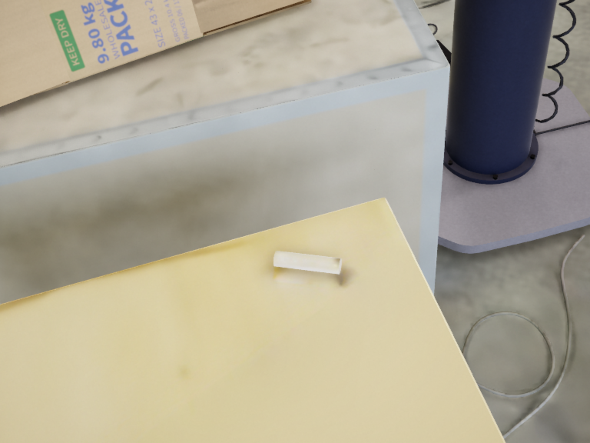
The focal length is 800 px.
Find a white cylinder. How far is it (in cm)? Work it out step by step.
Pixel: (333, 263)
Edge pixels: (273, 258), (341, 266)
Span in pixels = √((341 − 273)² + (266 − 258)²) = 68 px
Real span ≈ 6.0 cm
Depth = focal length × real span ÷ span in pixels = 800 × 6.0 ÷ 68 = 70.6 cm
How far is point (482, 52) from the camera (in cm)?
144.4
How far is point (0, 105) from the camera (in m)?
0.889
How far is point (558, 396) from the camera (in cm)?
140.2
